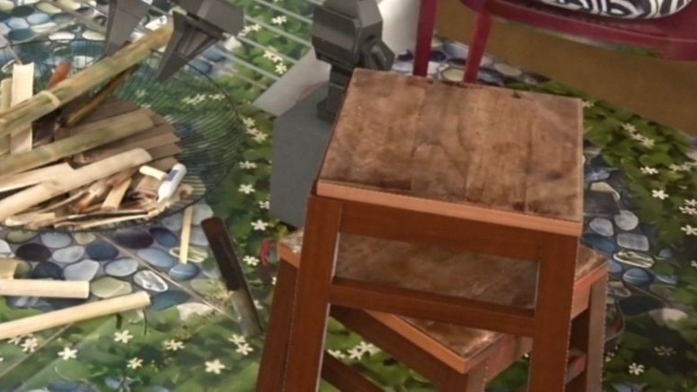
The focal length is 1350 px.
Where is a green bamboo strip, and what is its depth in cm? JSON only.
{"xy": [9, 122], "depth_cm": 185.6}
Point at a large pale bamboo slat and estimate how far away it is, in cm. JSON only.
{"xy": [13, 205], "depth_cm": 170.6}
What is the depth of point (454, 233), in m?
1.167
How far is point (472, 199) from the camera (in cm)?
116.0
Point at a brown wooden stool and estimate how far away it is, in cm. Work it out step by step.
Location: (404, 151)
Endpoints: (304, 227), (576, 261)
Size in the image = sqrt((576 - 304)**2 + (261 - 227)**2) = 274 px
Actual size ~ 23.2 cm
Depth = focal length * actual size / size in the image = 1350 * 23.2 / 274 = 114.3 cm
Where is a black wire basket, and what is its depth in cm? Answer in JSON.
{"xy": [115, 228], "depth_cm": 165.3}
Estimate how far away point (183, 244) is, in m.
1.719
